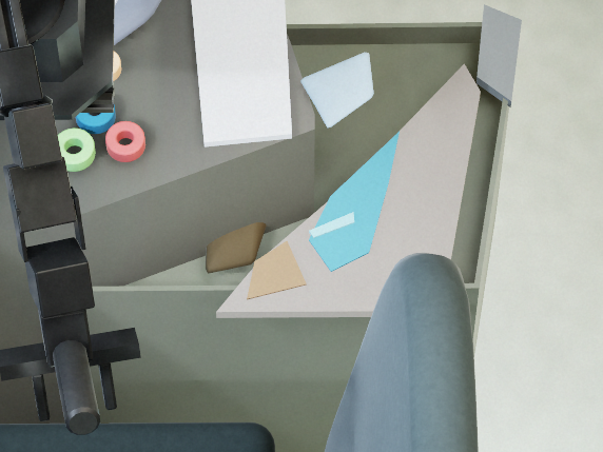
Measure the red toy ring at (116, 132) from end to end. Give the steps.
True size ≈ 3.7 cm
Edges: (125, 121), (125, 161)
Size in the image = 161 − 121 = 40 px
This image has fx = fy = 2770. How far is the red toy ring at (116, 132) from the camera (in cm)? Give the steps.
Distance = focal length × true size / size in the image = 2770 × 3.7 / 40 = 256.2 cm
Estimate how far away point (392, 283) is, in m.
1.932
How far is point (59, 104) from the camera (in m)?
2.182
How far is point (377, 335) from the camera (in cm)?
197.7
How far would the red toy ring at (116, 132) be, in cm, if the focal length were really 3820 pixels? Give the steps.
Distance = focal length × true size / size in the image = 3820 × 3.7 / 40 = 353.4 cm
